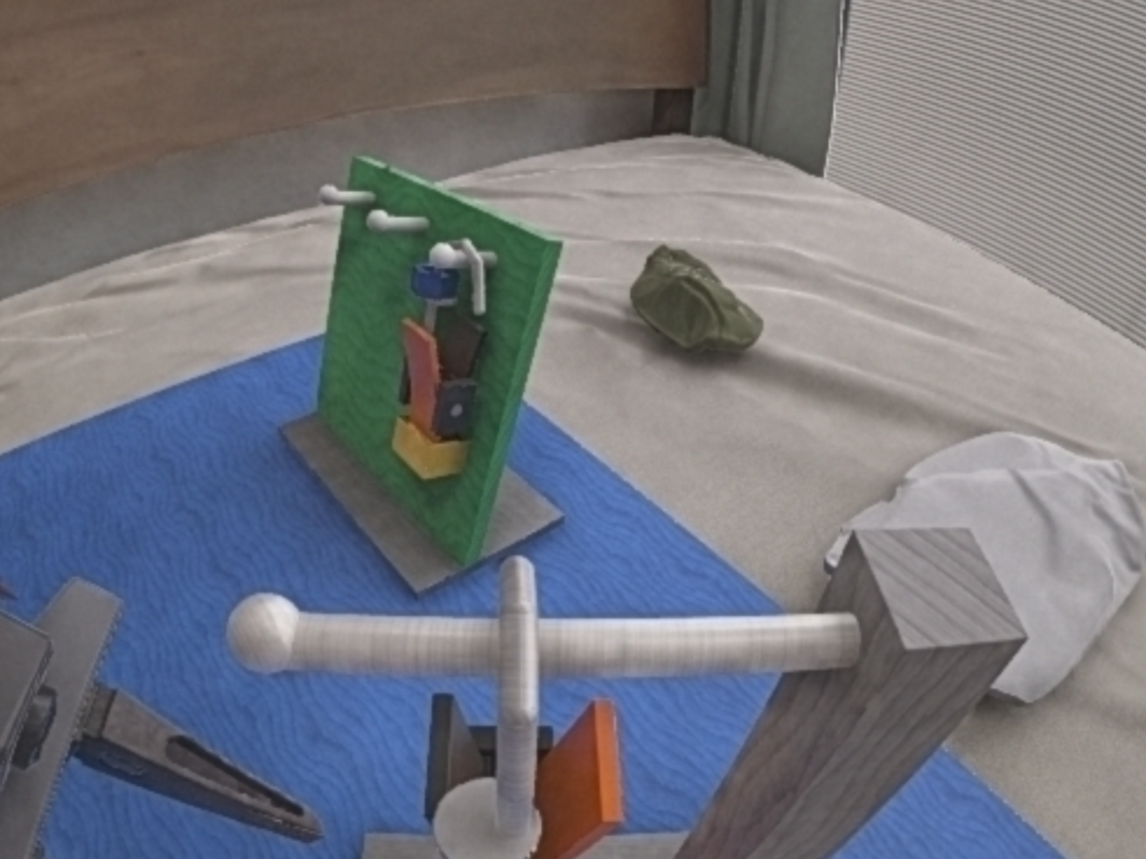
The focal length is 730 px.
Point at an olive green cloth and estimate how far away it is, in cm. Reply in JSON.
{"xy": [694, 292], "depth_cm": 57.4}
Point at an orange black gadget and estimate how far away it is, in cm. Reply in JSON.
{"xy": [451, 402], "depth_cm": 33.0}
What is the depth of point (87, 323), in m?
0.65
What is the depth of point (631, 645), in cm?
9.1
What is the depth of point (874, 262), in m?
0.81
